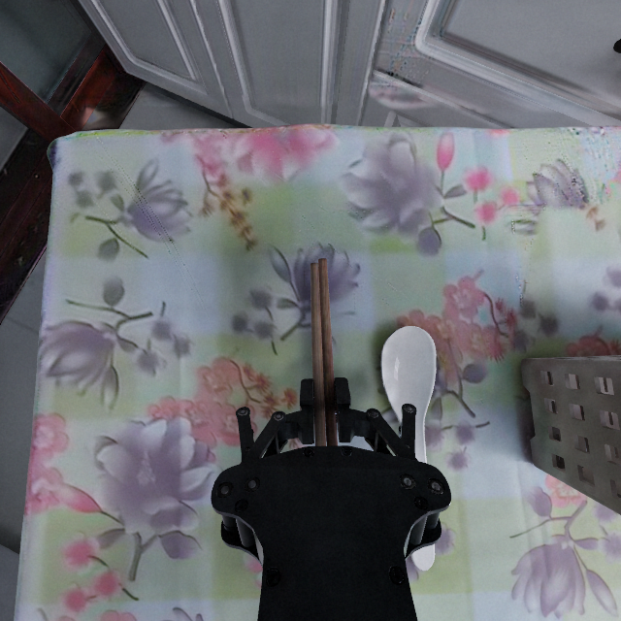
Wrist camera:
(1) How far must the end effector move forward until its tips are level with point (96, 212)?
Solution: 9.9 centimeters
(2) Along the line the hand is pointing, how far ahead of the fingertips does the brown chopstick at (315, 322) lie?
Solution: 1.3 centimeters
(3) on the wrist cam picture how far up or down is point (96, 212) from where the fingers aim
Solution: Up by 9.0 centimeters
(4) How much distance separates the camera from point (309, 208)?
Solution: 22.6 centimeters
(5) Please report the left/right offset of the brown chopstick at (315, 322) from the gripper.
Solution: Left by 0.5 centimeters
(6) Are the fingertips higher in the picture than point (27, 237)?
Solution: No
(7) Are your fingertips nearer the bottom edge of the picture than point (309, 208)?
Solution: Yes
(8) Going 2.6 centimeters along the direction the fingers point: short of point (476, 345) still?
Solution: Yes
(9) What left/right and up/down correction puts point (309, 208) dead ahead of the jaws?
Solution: Left by 1.0 centimeters, then up by 9.3 centimeters
